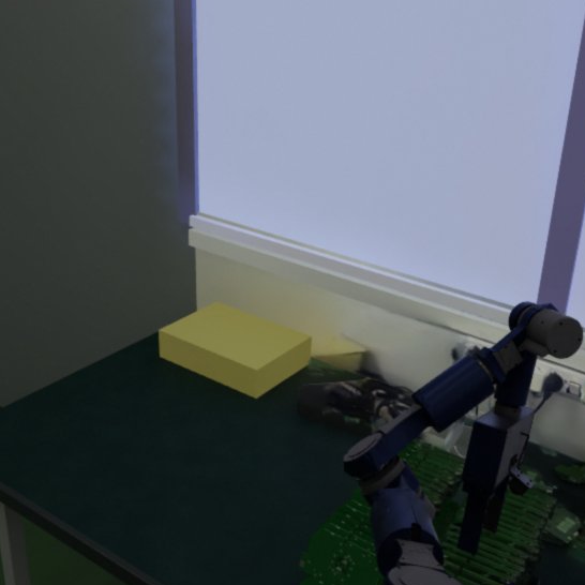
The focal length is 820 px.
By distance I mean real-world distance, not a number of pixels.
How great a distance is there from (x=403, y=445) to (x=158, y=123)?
1.431m

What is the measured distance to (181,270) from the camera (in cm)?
232.6

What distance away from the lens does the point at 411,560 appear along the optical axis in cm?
76.4

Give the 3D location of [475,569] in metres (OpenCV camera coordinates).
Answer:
(0.261, 0.395, 1.170)

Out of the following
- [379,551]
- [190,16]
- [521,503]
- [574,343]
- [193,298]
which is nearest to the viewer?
[379,551]

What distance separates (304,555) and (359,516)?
10.1 cm

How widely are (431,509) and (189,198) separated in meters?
1.320

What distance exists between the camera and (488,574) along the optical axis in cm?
116.0

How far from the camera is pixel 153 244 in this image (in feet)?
7.752

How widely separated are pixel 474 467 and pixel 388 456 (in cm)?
13.0

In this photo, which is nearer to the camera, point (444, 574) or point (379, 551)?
point (444, 574)

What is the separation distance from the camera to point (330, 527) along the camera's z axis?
123.2 centimetres

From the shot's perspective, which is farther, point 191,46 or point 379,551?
point 191,46

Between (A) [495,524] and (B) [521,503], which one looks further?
(B) [521,503]

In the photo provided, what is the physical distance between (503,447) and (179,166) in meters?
1.339

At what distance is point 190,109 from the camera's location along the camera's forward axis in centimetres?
204.9

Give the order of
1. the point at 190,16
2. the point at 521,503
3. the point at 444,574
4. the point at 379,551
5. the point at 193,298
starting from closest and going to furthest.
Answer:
the point at 444,574
the point at 379,551
the point at 521,503
the point at 190,16
the point at 193,298

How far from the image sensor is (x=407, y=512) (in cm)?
85.3

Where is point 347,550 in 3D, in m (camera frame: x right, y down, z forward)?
(0.081, 0.376, 1.199)

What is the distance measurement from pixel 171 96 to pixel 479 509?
4.701ft

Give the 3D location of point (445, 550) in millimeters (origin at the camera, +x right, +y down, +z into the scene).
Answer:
(222, 375, 1193)

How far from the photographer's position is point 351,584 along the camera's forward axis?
47.12 inches

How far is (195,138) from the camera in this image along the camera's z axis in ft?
6.812
